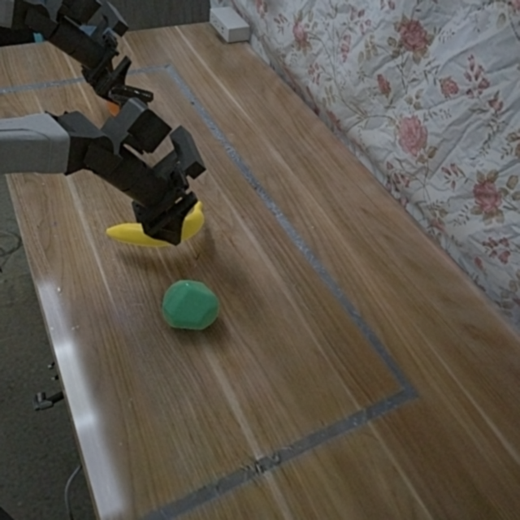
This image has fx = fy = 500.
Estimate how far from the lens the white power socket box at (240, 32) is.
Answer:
The depth is 56.8 in.
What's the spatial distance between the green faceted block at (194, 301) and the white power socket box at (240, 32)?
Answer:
approx 39.2 in
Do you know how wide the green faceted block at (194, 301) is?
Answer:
Close to 3.4 in.
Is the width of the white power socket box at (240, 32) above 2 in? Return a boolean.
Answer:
True
